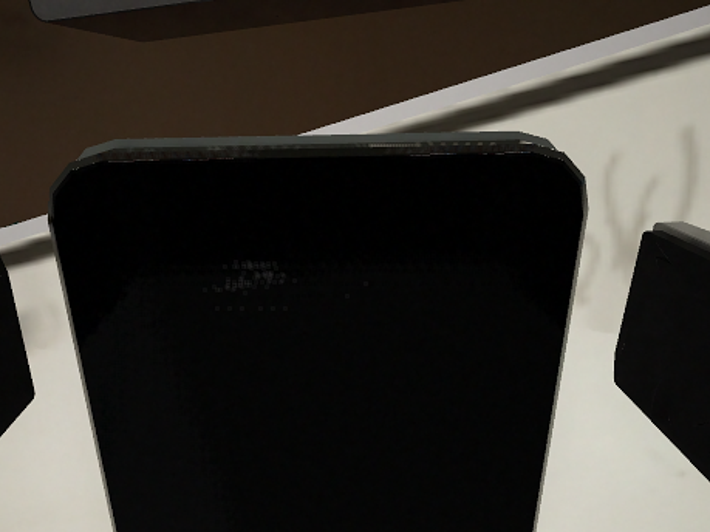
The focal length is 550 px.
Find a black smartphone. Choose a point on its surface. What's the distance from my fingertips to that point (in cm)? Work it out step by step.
Where the fingertips would meet: pixel (322, 317), depth: about 7.9 cm
Black smartphone: pixel (410, 308), depth: about 7.9 cm
Ahead = object depth - fingertip depth = 7.9 - 7.9 = 0.0 cm
Right of the fingertips: about 1.3 cm
Down from the fingertips: about -0.1 cm
Distance = sqrt(ahead^2 + right^2 + down^2) = sqrt(0.0^2 + 1.3^2 + (-0.1)^2) = 1.3 cm
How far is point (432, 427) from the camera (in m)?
0.087
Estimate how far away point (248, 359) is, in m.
0.082
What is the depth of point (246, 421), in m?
0.086
